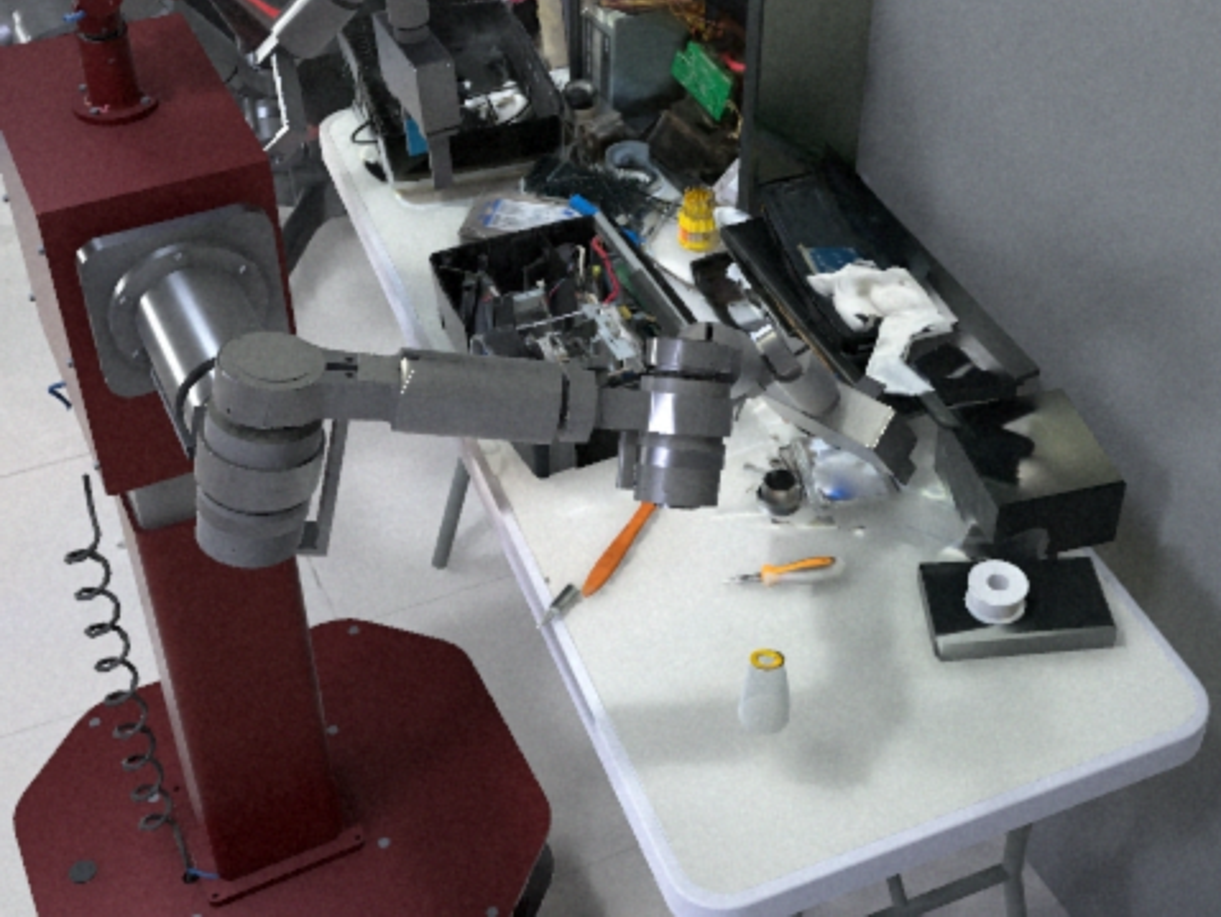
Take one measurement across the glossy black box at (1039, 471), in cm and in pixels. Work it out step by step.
Real span ~ 16.8 cm
Edges: (950, 496), (1107, 454)
Span in the image = sqrt((1107 - 950)**2 + (496 - 454)**2) = 163 px
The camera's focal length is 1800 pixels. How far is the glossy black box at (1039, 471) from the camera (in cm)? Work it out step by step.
Depth = focal length * real span / span in the image = 1800 * 16.8 / 163 = 185.5 cm
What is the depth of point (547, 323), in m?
2.002
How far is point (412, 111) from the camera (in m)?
2.007
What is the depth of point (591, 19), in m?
2.383
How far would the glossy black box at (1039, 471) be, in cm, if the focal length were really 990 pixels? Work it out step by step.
Depth = focal length * real span / span in the image = 990 * 16.8 / 163 = 102.0 cm
